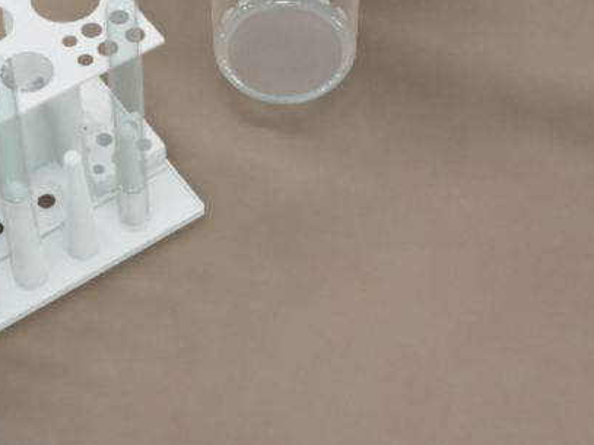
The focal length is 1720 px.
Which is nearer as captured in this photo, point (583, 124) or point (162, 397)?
point (162, 397)

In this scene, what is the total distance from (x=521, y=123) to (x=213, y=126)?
152 mm

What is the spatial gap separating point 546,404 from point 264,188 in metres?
0.17

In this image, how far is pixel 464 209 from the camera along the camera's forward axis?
818mm

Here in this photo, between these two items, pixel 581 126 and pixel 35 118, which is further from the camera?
pixel 581 126

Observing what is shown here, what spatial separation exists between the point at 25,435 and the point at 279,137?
0.650ft

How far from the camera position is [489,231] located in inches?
31.93

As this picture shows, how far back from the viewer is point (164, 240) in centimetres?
80.3

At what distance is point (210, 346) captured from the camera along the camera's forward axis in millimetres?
771

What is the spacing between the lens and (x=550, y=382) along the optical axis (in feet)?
2.51

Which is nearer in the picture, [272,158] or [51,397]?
[51,397]

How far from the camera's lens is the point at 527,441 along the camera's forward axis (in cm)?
74.8

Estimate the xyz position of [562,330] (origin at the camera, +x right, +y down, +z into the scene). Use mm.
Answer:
(120, 49, 781)

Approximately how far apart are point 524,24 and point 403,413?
23.9cm

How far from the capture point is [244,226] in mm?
809

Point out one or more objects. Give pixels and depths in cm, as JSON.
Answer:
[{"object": "clear test tube", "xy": [124, 158], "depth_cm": 75.4}]

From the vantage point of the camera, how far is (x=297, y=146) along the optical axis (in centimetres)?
83.7

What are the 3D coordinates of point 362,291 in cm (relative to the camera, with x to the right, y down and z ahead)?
(3.0, 3.1, 79.0)
